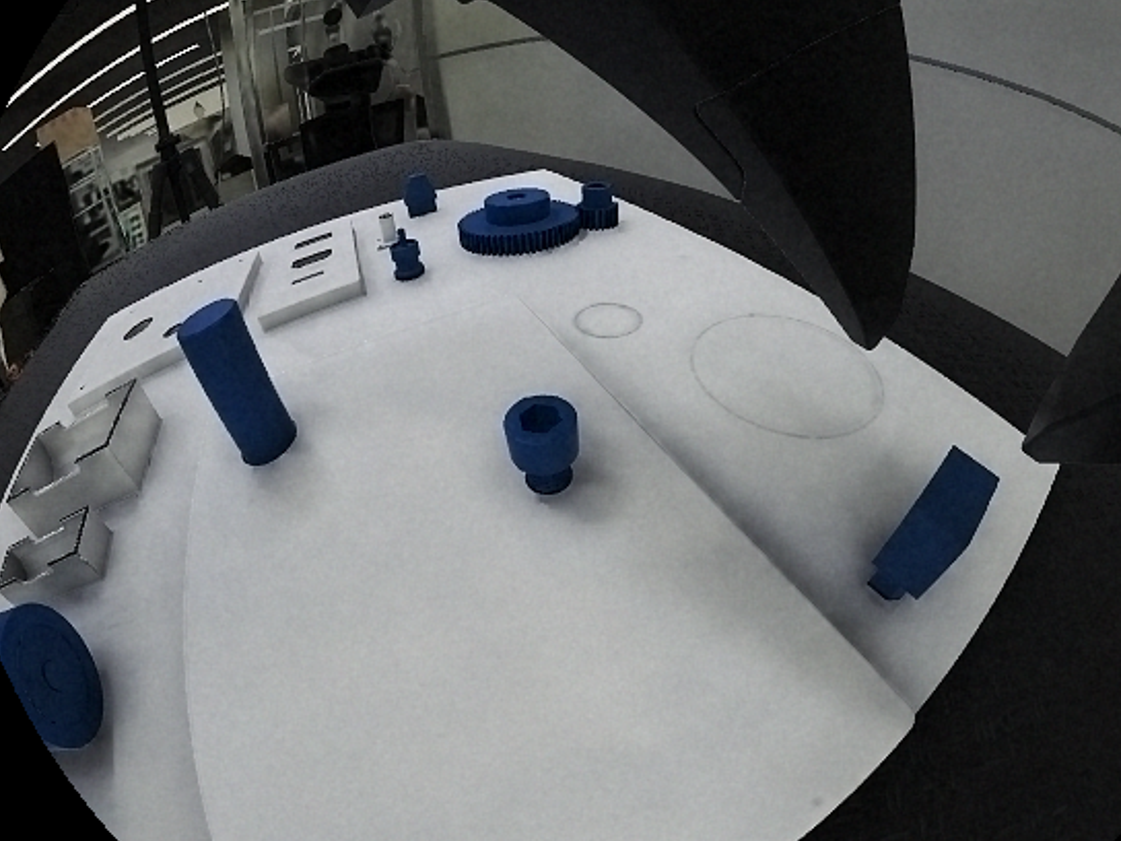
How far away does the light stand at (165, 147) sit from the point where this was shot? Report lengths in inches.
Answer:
16.7
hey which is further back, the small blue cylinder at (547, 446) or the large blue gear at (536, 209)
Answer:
large blue gear
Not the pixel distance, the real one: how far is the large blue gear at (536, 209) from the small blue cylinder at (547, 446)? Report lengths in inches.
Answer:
6.5
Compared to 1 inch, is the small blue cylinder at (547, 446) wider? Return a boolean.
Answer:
false
